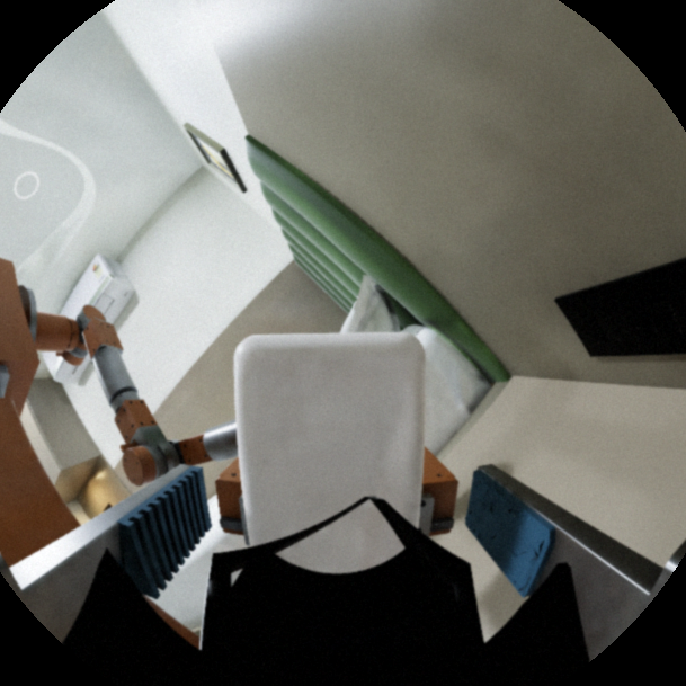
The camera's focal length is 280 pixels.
Question: How far apart, point to point, are the white rectangular box at column 113, row 291 and the dark wall panel at column 644, row 299? In m, please.
Answer: 2.034 m.

Question: Tell me how far into the scene the white rectangular box at column 113, row 291 sits, measured from the camera. In m, please.
Answer: 1.285 m.

Question: Given 0.8 m, is the surface at column 220, row 287 nearer the camera than that? Write 1 for yes and 0 for no.
Answer: 0

Question: Which is the more distant of the surface at column 401, row 482 and the dark wall panel at column 644, row 299?
Answer: The dark wall panel at column 644, row 299.

Question: Quick check: how far is the surface at column 220, row 287 from the surface at column 470, row 211? In m, please.
Answer: 1.460 m.

Question: Depth order question: does the surface at column 207, row 406 come after the surface at column 470, row 211 going away from the camera? Write 1 for yes and 0 for no.
Answer: 1

